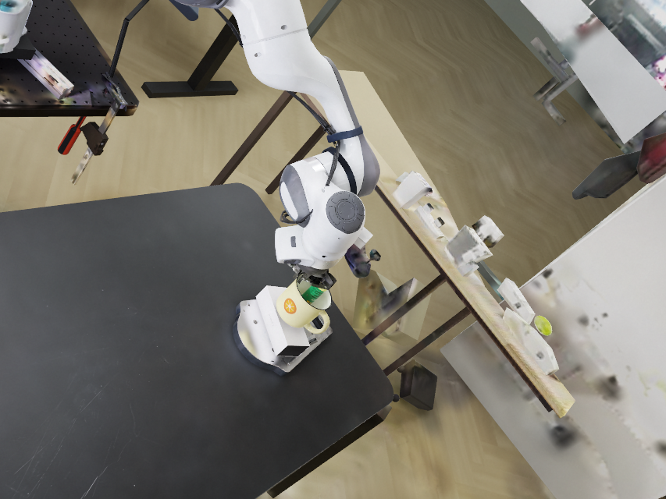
The spot at x=191, y=245 lies at roughly 1.5m from the camera.
The silver metal plate at pixel x=251, y=338 lies at roughly 1.4m from the camera.
The spot at x=340, y=266 lies at roughly 3.2m from the camera.
The spot at x=379, y=185 lies at roughly 2.3m from the camera.
The spot at x=268, y=257 lies at roughly 1.7m from the camera.
The spot at x=146, y=374 lies at roughly 1.2m from the camera.
